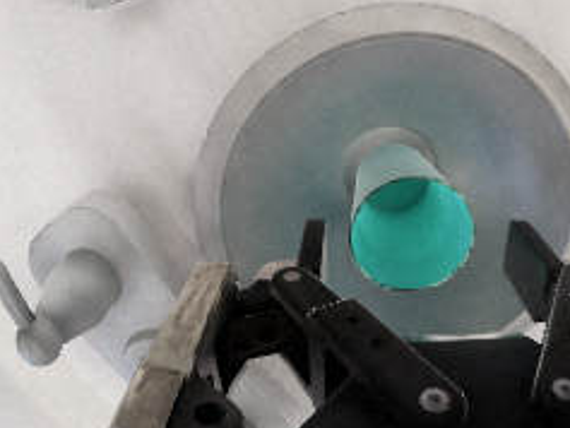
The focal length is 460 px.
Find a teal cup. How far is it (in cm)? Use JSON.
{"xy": [386, 229], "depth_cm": 22.3}
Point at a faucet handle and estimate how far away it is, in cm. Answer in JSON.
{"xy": [87, 275], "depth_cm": 15.3}
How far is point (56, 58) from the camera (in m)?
0.14
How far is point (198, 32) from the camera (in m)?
0.14
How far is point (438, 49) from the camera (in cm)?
16.4
